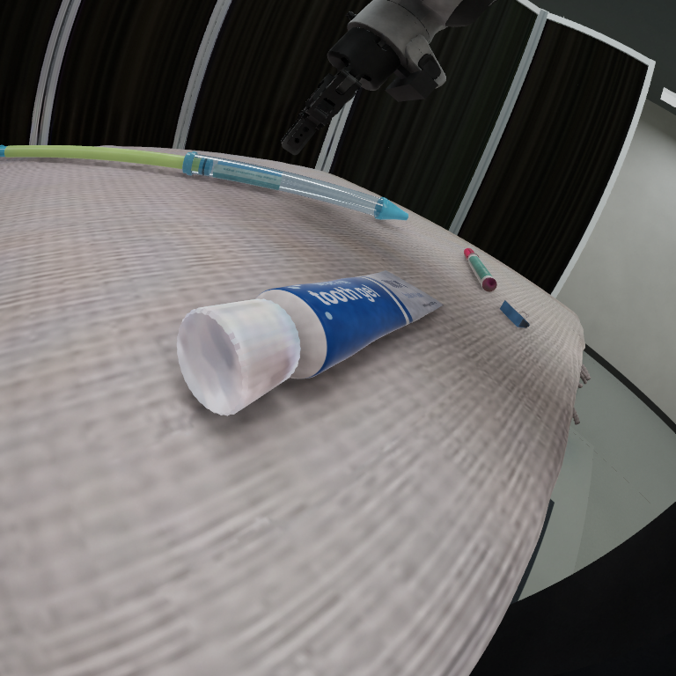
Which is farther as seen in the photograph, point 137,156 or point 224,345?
point 137,156

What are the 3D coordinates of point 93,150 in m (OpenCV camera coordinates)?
(-0.306, -0.236, 0.289)

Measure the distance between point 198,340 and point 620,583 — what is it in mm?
315

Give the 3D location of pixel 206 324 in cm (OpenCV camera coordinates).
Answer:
(-3.4, -0.4, 8.1)

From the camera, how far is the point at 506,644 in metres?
0.184

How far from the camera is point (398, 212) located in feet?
1.371

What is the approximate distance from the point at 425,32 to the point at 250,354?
0.400 m

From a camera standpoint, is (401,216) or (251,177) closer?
(251,177)

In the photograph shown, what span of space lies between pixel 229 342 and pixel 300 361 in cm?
3.4

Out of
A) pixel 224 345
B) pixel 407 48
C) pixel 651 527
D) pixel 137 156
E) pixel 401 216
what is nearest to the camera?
pixel 224 345

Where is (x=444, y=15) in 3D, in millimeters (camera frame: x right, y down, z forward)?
(107, -325, 208)

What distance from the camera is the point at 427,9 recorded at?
21.7cm

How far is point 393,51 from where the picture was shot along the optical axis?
0.862 feet

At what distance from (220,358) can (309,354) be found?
3.3 centimetres

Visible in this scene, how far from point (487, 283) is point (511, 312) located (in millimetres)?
59

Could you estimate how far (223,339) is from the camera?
79 millimetres

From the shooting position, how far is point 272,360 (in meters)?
0.088

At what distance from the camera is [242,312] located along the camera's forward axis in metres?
0.086

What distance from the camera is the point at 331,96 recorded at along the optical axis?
26.5 centimetres

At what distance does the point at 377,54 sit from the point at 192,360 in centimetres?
36.4

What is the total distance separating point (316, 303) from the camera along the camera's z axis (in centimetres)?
11.1

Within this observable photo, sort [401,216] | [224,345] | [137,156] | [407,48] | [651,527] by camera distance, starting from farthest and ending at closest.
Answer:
[401,216]
[137,156]
[407,48]
[651,527]
[224,345]
